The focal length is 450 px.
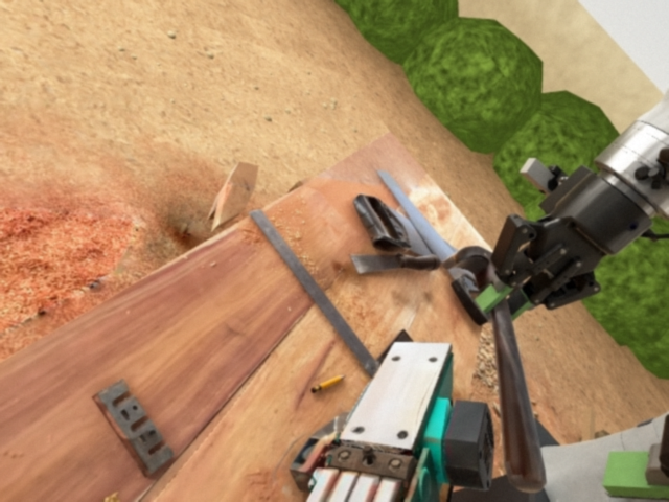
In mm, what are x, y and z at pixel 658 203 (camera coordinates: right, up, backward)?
(285, 42, -393)

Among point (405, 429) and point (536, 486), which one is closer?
point (536, 486)

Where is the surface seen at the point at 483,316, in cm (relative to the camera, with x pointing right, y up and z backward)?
(31.2, -13.7, -93.3)

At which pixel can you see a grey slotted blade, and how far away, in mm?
(105, 396), 382 mm

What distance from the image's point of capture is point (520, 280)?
46.5 centimetres

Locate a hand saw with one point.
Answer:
[393,236]

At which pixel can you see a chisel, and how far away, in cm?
(420,263), 88.0 cm

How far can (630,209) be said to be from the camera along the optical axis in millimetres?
404

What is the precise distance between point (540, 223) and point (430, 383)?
20.5cm

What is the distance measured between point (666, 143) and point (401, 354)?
1.141 feet

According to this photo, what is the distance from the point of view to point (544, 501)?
2.390 feet

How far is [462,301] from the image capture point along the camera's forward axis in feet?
3.111

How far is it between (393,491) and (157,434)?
0.211 metres

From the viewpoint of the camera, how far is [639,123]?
1.341ft

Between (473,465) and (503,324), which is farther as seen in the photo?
(503,324)

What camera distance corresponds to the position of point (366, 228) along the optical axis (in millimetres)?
856

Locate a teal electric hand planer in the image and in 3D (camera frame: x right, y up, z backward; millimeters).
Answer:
(410,432), at (74, -176, -433)

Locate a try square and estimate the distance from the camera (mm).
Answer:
[300, 269], 655 mm

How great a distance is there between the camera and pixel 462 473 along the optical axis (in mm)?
417

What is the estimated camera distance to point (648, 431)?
692mm

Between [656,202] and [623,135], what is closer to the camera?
[656,202]

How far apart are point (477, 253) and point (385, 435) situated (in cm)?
22.5
